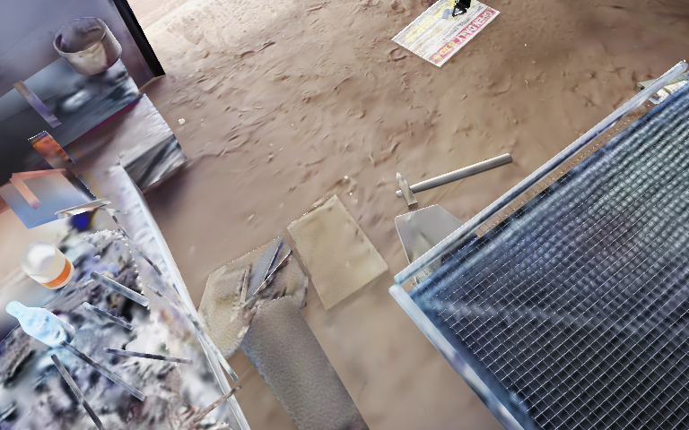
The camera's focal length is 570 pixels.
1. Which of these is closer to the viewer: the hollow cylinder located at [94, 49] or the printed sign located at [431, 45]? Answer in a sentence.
Of the two, the hollow cylinder located at [94, 49] and the printed sign located at [431, 45], the one nearest the camera is the hollow cylinder.
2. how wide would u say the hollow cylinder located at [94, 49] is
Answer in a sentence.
The breadth of the hollow cylinder located at [94, 49] is about 22 centimetres.
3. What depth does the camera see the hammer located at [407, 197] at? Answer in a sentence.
The distance between the camera and the hammer located at [407, 197] comes out to 230 centimetres.
